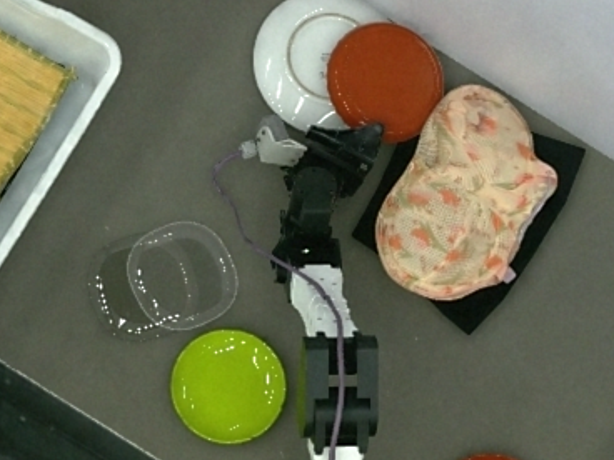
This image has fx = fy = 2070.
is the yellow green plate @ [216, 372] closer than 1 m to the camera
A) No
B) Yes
A
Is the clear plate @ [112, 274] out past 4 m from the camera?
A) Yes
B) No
B
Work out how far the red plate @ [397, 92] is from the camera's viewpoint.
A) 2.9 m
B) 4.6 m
A
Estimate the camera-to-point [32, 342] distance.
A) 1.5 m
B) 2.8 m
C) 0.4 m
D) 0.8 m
B
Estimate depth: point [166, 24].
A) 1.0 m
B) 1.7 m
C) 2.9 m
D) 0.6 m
C
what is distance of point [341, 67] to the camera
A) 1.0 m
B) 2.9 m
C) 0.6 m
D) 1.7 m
B
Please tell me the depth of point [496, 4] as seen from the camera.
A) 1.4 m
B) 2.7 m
B
